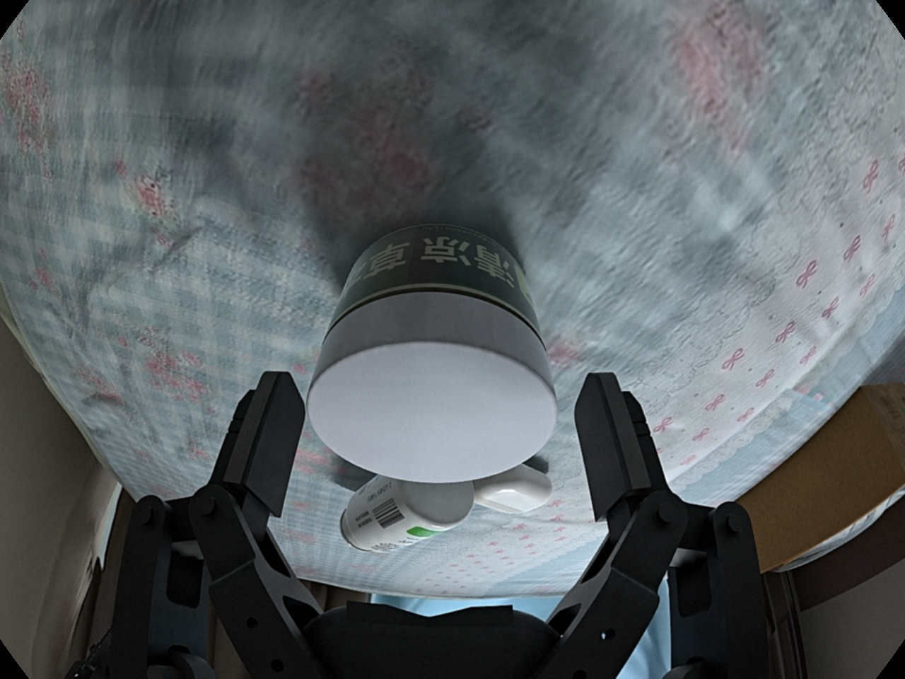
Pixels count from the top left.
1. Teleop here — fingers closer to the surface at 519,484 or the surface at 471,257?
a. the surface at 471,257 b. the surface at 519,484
a
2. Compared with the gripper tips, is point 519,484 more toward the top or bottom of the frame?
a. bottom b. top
a
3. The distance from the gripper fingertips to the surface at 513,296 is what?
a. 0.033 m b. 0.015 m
a
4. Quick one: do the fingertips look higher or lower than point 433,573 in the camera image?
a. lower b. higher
b
